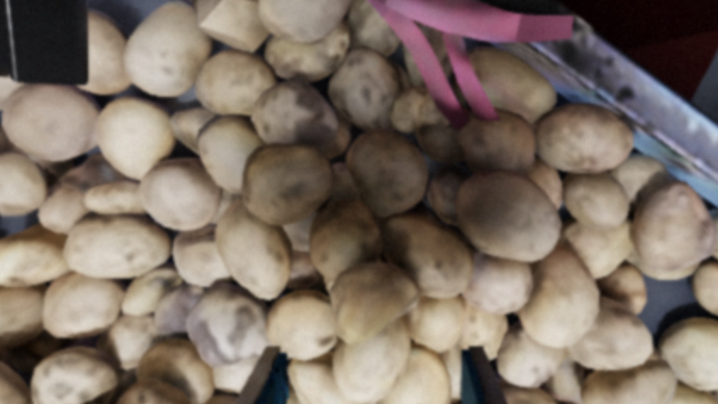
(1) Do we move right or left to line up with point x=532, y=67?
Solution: Looks like right.
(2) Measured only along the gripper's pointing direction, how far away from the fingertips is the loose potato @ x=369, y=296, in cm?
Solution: Approx. 3.6 cm.
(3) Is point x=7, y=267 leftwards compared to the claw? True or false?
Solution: true
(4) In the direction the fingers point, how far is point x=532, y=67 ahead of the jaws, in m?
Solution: 0.116 m ahead.
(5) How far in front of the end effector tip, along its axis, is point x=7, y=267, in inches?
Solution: Around 2.9 in to go.
